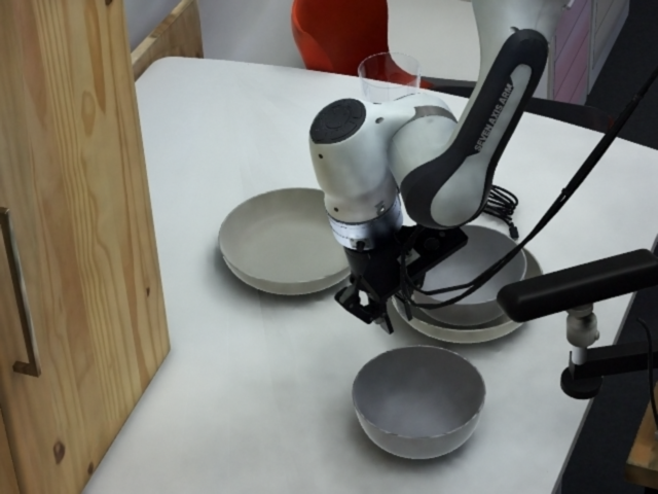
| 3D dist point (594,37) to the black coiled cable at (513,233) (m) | 1.54 |
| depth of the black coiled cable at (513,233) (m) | 2.66 |
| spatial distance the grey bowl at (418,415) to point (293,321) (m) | 0.25 |
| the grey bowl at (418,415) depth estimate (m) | 2.38 |
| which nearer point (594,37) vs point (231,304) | point (231,304) |
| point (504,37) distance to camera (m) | 2.02 |
